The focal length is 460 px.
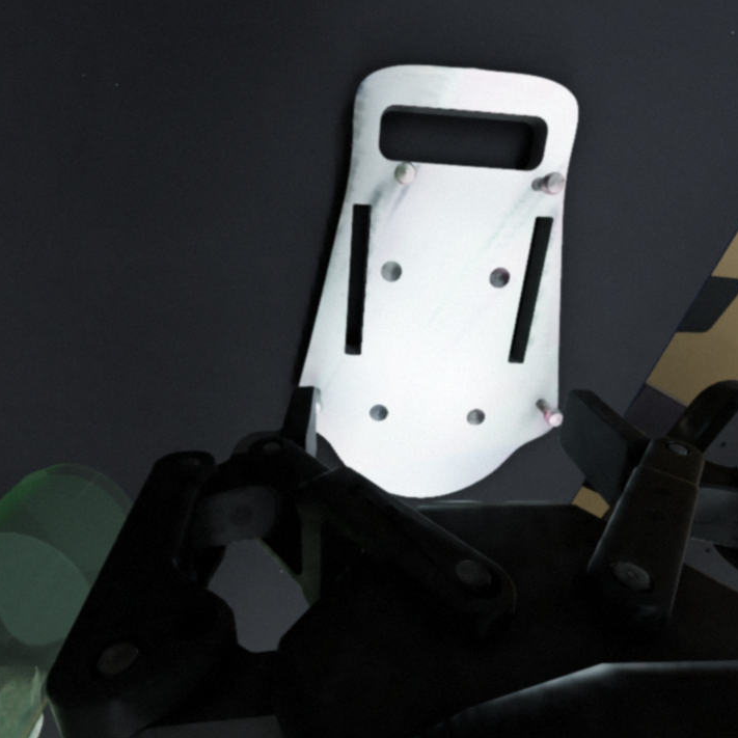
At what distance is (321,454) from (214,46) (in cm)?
27.3

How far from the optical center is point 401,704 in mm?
58

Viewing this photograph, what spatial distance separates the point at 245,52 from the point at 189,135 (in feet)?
0.19

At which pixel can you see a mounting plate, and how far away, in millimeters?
(427, 379), 316 millimeters

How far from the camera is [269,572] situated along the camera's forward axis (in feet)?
1.30

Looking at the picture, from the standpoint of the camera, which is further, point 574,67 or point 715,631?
point 574,67

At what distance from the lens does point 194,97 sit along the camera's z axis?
0.879 ft

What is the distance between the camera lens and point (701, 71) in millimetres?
277

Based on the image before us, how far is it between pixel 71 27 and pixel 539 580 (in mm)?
346

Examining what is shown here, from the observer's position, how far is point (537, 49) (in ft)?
0.88

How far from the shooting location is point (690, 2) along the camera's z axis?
0.27 m

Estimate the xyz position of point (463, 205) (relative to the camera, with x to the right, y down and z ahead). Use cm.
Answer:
(5.7, -9.8, 27.6)

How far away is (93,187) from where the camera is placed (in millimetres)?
282

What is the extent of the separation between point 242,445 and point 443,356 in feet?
0.69

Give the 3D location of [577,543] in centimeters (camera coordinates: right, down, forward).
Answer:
(3.9, 3.2, 8.5)

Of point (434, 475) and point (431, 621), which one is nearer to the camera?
point (431, 621)

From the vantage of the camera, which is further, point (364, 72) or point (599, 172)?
point (599, 172)

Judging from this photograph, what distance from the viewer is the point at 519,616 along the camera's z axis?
70 millimetres
